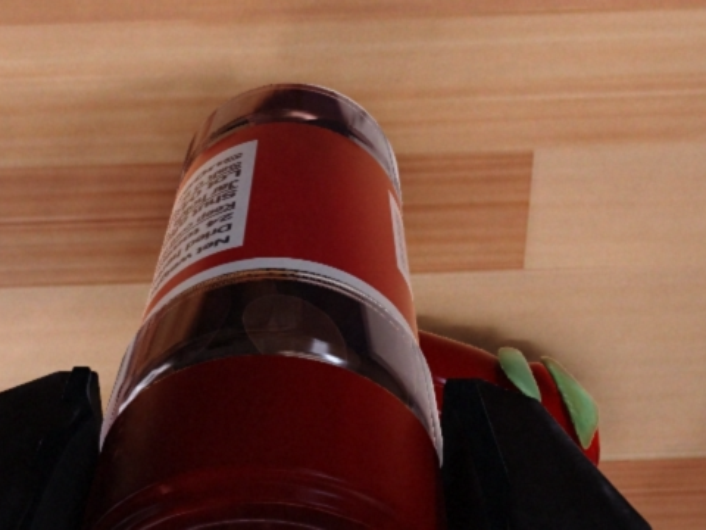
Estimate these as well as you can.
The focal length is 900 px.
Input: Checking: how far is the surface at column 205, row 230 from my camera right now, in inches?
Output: ~5.1 inches
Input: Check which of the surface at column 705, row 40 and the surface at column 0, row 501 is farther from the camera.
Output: the surface at column 705, row 40
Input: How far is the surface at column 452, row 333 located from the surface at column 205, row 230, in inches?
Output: ~4.2 inches
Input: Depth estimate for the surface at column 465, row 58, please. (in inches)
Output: ~7.5 inches
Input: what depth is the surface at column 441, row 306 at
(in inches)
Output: ~8.6 inches
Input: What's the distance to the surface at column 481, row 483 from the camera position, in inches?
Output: ~3.8 inches
